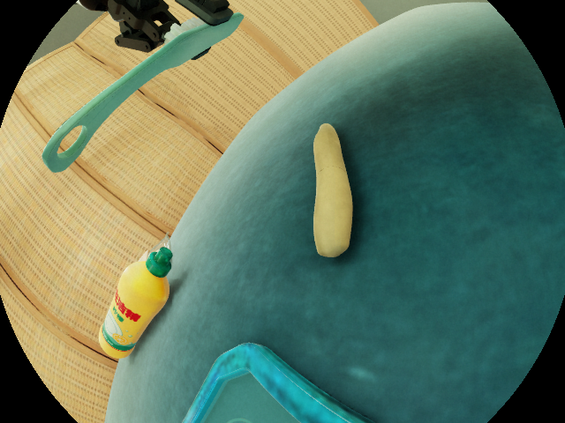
From where the picture was taken, the yellow bottle at (136, 290) is about 15.4 cm away.
The camera's distance to the point at (207, 78) is greater than its distance to the mint green brush at (192, 35) by 63.0 cm.
The depth of the point at (323, 113) is 18.1 cm.
The z-distance from the camera to the point at (203, 25) is 7.9 cm.
The camera's distance to the point at (230, 209) is greater than its distance to the point at (273, 272) by 10.6 cm.
The distance between the camera and the point at (172, 192) comes out to 61.4 cm.
Relative to the camera, the point at (194, 140) sits at a depth of 73.3 cm.
From the mint green brush at (192, 35) to the point at (207, 78) it is 83.4 cm.
